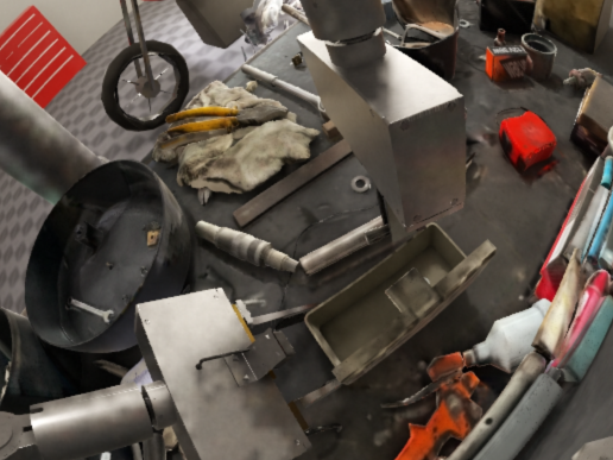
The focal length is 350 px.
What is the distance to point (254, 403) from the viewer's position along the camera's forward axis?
0.787 feet

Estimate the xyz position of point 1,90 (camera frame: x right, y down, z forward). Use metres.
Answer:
(-0.473, -0.238, 0.372)

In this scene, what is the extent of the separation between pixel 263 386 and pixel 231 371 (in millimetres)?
29

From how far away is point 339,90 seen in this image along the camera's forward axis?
0.216m

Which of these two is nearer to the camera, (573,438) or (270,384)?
(573,438)

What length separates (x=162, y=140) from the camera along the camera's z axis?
1.716 feet

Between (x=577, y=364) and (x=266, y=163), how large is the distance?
0.421m

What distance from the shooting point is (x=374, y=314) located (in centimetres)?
36.4

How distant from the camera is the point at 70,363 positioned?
399 mm

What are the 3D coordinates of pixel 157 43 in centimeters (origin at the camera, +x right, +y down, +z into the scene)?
(-81.3, -109.0, 167.3)

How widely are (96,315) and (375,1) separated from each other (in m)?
0.513

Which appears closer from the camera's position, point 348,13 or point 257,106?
point 348,13

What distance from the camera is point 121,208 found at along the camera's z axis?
0.528 m

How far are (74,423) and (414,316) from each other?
0.834ft

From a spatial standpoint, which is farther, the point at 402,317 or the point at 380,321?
the point at 380,321

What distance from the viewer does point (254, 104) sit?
52.7 cm

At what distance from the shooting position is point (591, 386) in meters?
0.171
